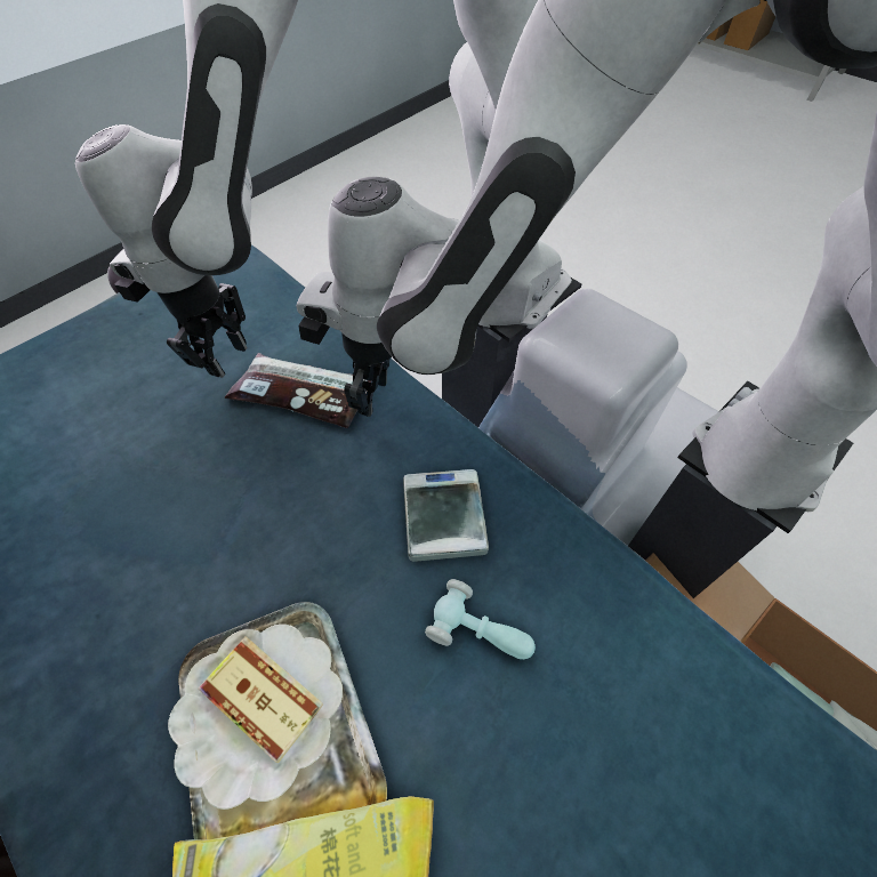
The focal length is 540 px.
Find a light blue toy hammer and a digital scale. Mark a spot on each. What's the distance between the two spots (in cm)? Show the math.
Light blue toy hammer: pixel (498, 635), depth: about 62.9 cm
Digital scale: pixel (447, 517), depth: about 72.5 cm
Difference in the image plane: about 13.5 cm
Depth difference = 72.5 - 62.9 = 9.6 cm
Straight-line distance = sqrt(difference in the image plane^2 + depth difference^2) = sqrt(13.5^2 + 9.6^2) = 16.6 cm
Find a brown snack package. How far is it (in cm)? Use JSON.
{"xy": [281, 387], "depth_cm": 85.0}
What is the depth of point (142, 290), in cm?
75.2
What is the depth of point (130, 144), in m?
0.59
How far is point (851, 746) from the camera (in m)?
0.59
